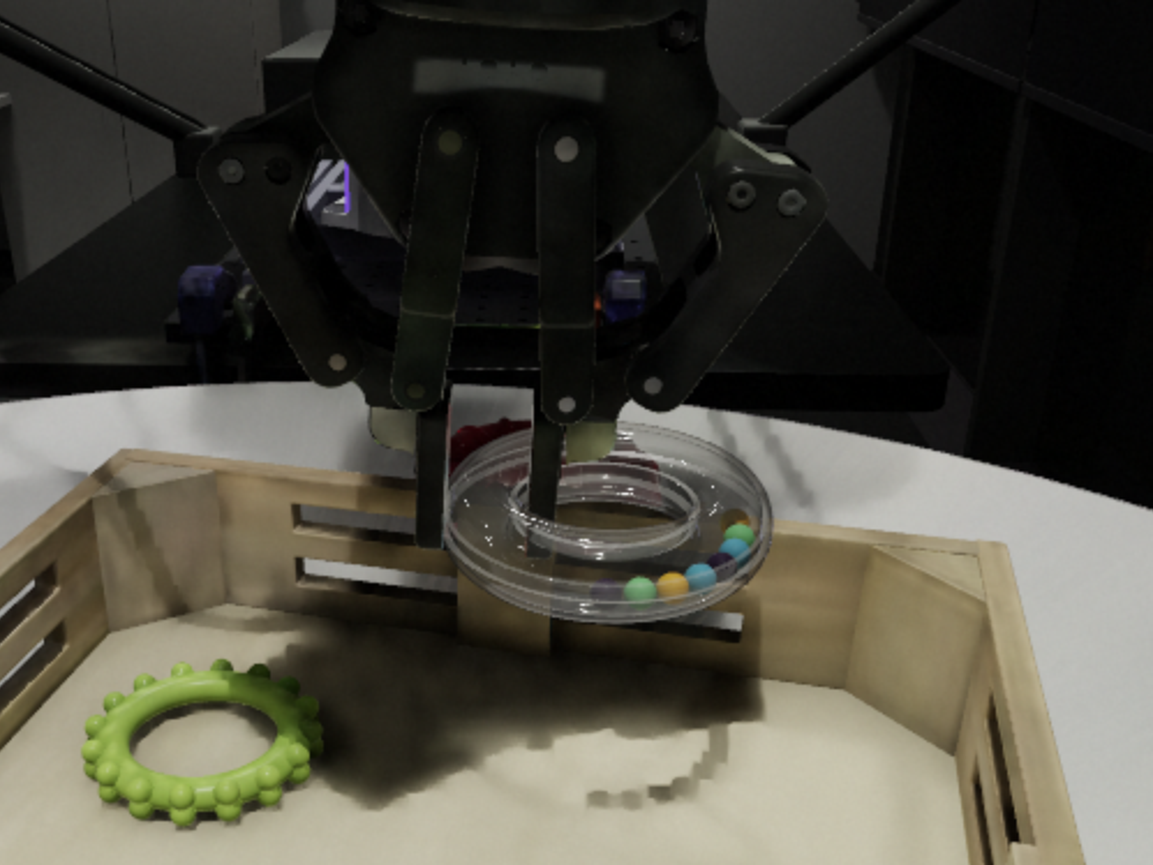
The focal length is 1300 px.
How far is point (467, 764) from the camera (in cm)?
37.0
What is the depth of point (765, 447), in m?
0.573
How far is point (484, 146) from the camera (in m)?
0.275
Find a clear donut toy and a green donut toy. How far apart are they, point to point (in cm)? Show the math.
Clear donut toy: pixel (574, 574), depth ≈ 29.5 cm
Green donut toy: pixel (132, 782), depth ≈ 34.5 cm
Difference in the image plane ≈ 12.4 cm
Depth difference = 34.5 - 29.5 = 5.0 cm
Straight-line distance = √(difference in the image plane² + depth difference²) = √(12.4² + 5.0²) = 13.4 cm
